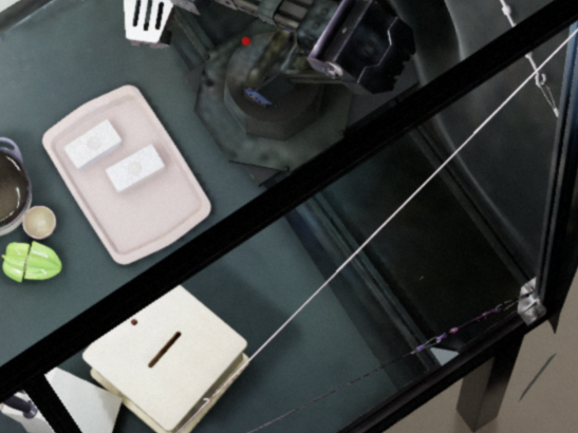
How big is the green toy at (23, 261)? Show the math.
True span: about 7.3 cm
Endpoints: (3, 263), (59, 258)
Span in the image = sqrt((59 - 3)^2 + (263 - 258)^2) = 56 px
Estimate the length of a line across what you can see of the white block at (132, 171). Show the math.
True span: about 7.2 cm
Endpoints: (112, 183), (159, 156)
Span in the image = sqrt((159 - 112)^2 + (183 - 156)^2) = 54 px
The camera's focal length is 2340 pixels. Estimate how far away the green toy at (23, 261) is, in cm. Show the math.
Distance = focal length * true span / span in the image = 2340 * 7.3 / 56 = 305.0 cm
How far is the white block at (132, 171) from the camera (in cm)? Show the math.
Distance = focal length * true span / span in the image = 2340 * 7.2 / 54 = 312.0 cm
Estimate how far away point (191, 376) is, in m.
2.944
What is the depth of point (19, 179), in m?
3.073
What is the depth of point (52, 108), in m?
3.172
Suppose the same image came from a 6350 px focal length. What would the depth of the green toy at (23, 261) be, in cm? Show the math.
Distance = focal length * true span / span in the image = 6350 * 7.3 / 56 = 827.8 cm
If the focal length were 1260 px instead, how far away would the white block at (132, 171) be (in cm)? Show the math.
Distance = focal length * true span / span in the image = 1260 * 7.2 / 54 = 168.0 cm
